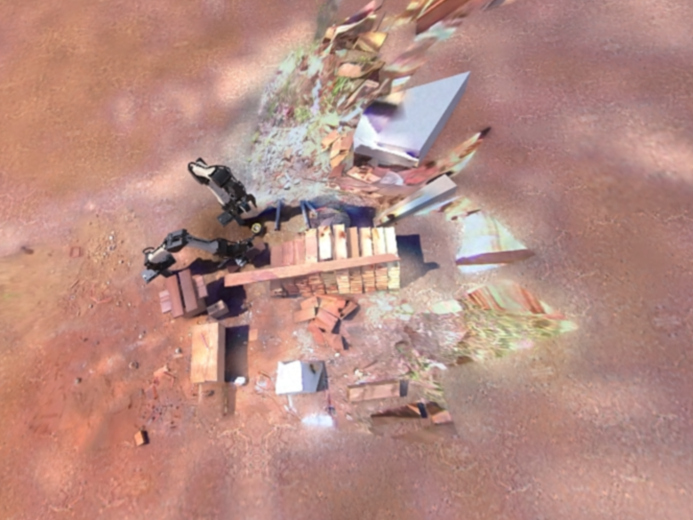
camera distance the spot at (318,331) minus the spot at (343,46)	-0.8 m
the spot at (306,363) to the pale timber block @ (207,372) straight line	0.5 m
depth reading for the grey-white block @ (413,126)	2.4 m
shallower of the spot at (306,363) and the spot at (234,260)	the spot at (306,363)
